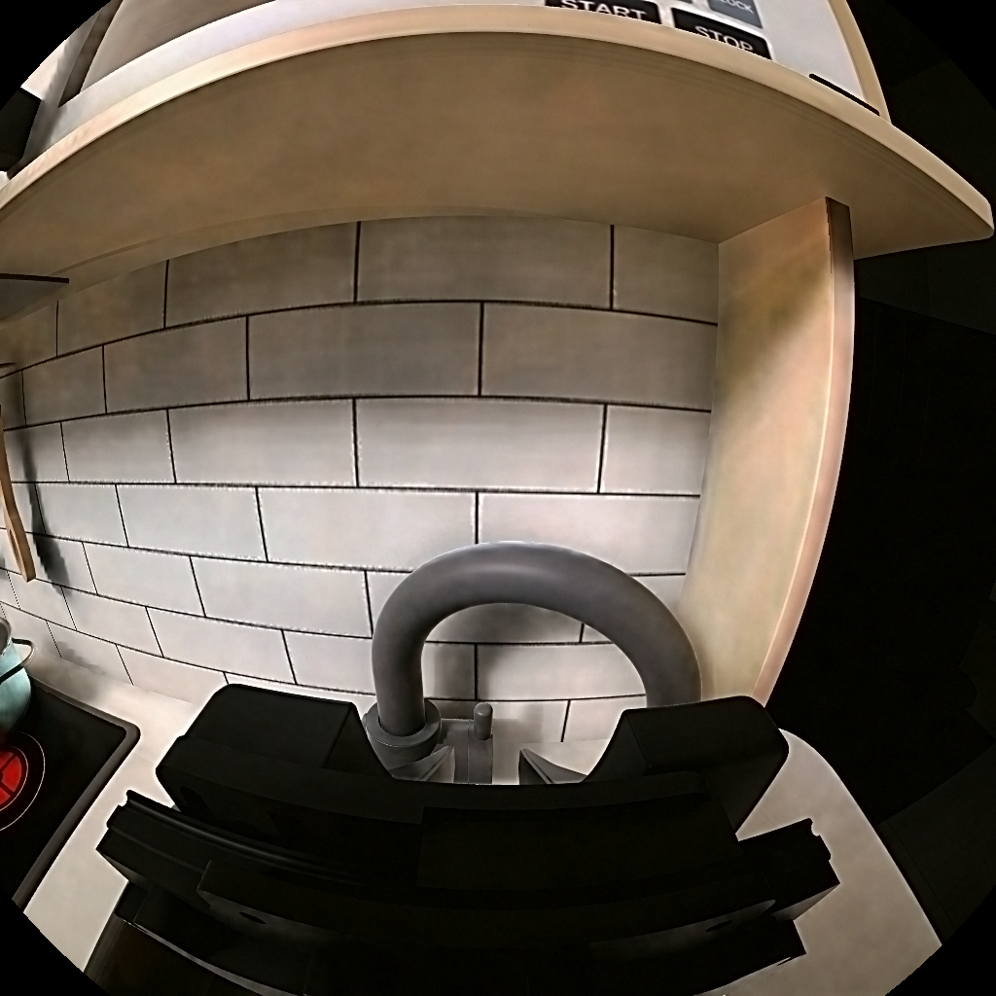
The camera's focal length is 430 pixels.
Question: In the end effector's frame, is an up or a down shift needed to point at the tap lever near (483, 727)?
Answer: down

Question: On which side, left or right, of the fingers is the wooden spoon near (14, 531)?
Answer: left

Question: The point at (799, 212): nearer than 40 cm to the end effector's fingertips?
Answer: yes

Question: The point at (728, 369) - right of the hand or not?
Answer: yes

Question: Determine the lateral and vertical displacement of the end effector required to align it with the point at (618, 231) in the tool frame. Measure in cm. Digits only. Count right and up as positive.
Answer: 5.1, 18.8

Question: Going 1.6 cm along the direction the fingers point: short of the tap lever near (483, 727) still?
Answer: yes

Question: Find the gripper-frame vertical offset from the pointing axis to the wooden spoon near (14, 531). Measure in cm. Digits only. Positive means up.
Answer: 6.7

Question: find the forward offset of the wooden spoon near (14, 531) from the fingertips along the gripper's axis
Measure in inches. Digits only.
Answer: 1.3

